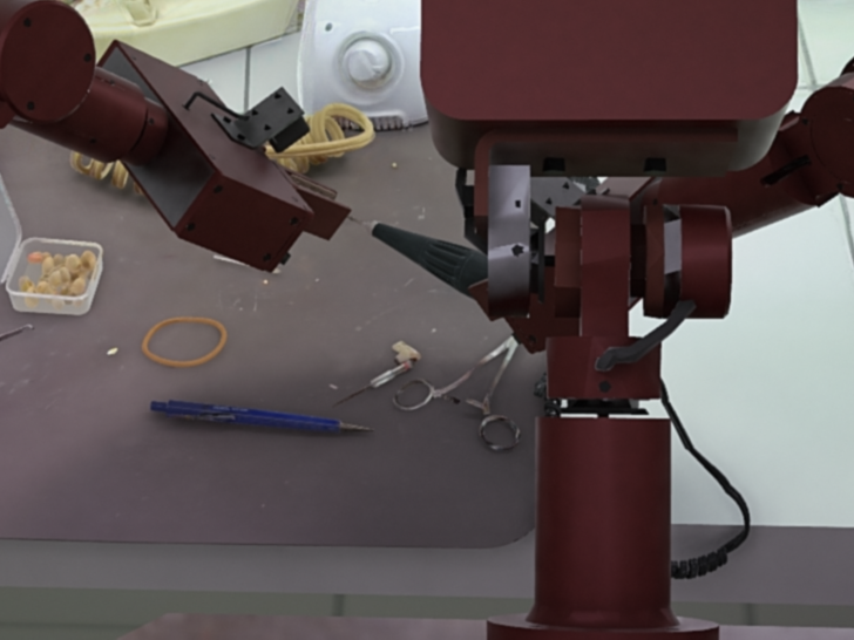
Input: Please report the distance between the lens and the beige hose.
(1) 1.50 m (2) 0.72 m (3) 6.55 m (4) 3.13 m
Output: 1
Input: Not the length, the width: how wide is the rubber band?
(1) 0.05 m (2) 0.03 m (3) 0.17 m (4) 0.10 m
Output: 1
